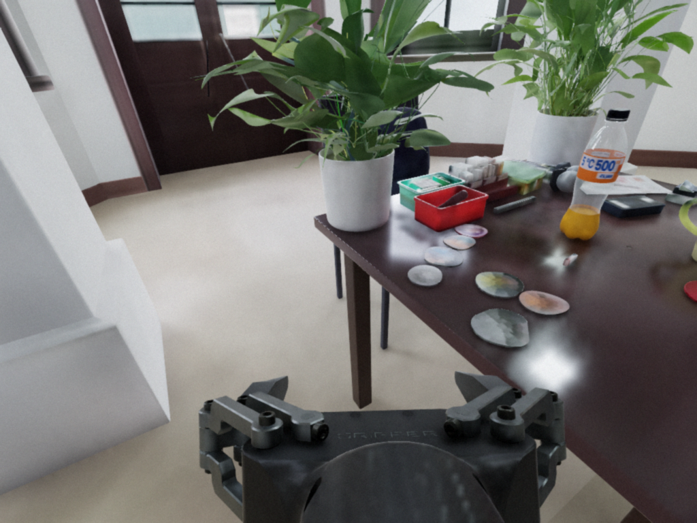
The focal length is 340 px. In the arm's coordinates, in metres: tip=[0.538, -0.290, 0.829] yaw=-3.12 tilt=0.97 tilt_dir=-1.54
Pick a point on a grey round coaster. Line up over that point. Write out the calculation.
Grey round coaster: at (494, 326)
Where the gripper would land: below the image
Error right in the image ≈ 0.190 m
Error up in the image ≈ 0.213 m
Image right, in the arm's axes = (cos(yaw), sin(yaw)) = (cos(-3.12), sin(-3.12)) = (-1.000, -0.022)
Image up, in the arm's axes = (-sin(yaw), cos(yaw)) = (0.022, -1.000)
Move = error right * image right + error up * image up = 0.190 * (-1.000, -0.022) + 0.213 * (0.022, -1.000) = (-0.185, -0.217) m
Target = tip + move = (0.538, -0.290) + (-0.185, -0.217) = (0.353, -0.507) m
Distance to move = sqrt((-0.185)^2 + (-0.217)^2) = 0.285 m
Lined up before the move (within 0.02 m)? 0.285 >= 0.02, so no
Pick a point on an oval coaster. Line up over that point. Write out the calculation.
Oval coaster: at (555, 307)
Where the gripper would land: below the image
Error right in the image ≈ 0.295 m
Error up in the image ≈ 0.250 m
Image right, in the arm's axes = (cos(yaw), sin(yaw)) = (cos(-3.12), sin(-3.12)) = (-1.000, -0.022)
Image up, in the arm's axes = (-sin(yaw), cos(yaw)) = (0.022, -1.000)
Move = error right * image right + error up * image up = 0.295 * (-1.000, -0.022) + 0.250 * (0.022, -1.000) = (-0.289, -0.256) m
Target = tip + move = (0.538, -0.290) + (-0.289, -0.256) = (0.249, -0.546) m
Distance to move = sqrt((-0.289)^2 + (-0.256)^2) = 0.386 m
Lined up before the move (within 0.02 m)? 0.386 >= 0.02, so no
